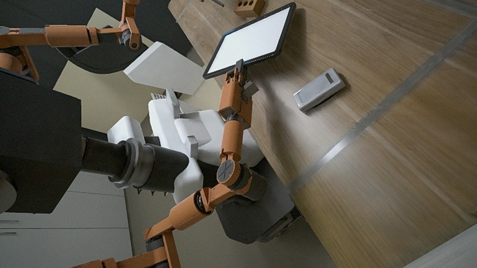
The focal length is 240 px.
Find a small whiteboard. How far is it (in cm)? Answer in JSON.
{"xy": [258, 44], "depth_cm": 67.4}
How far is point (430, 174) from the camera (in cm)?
40.5
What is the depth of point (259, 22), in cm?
74.5
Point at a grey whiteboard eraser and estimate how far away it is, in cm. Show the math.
Position in the image: (308, 100)
Opposite edges: (311, 81), (325, 101)
Size in the image = √((325 − 311)² + (101 − 81)²) = 24 px
Actual size ≈ 5.7 cm
Distance = focal length × actual size ÷ size in the image = 240 × 5.7 ÷ 24 = 57.0 cm
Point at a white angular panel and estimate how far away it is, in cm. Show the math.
Position in the image: (168, 69)
Opposite edges: (139, 56), (195, 91)
Size in the image = √((195 − 139)² + (91 − 56)²) = 66 px
Actual size ≈ 61.3 cm
Distance = focal length × actual size ÷ size in the image = 240 × 61.3 ÷ 66 = 222.9 cm
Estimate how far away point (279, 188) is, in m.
1.121
